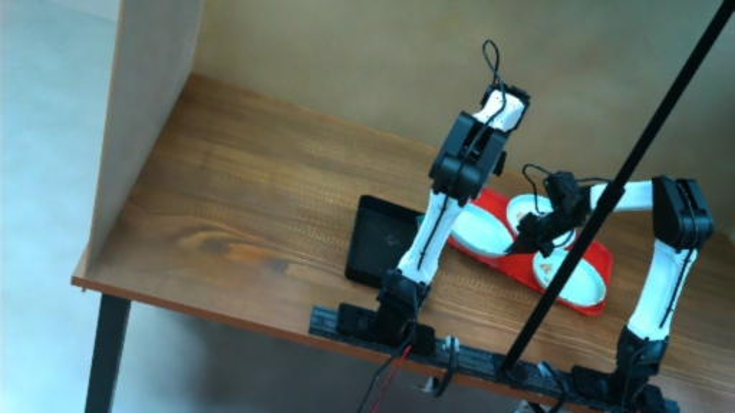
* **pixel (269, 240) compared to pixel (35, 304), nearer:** pixel (269, 240)
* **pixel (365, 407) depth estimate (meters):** 2.33
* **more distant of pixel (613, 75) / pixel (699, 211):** pixel (613, 75)
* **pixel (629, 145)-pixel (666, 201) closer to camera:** pixel (666, 201)
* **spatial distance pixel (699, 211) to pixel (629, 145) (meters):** 0.72
